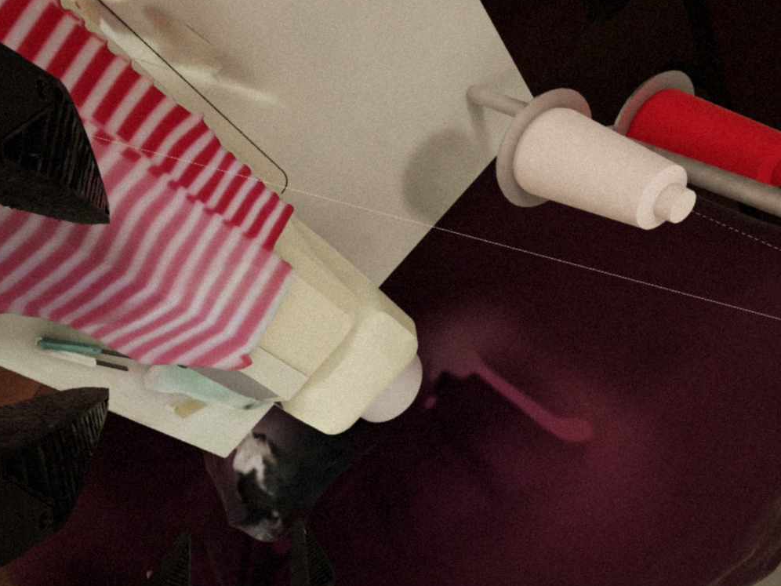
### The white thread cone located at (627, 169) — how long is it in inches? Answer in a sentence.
My estimate is 5 in.

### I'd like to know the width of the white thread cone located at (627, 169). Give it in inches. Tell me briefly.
Best guess: 2 in.

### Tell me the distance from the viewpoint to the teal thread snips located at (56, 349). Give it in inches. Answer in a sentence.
It's about 22 in away.

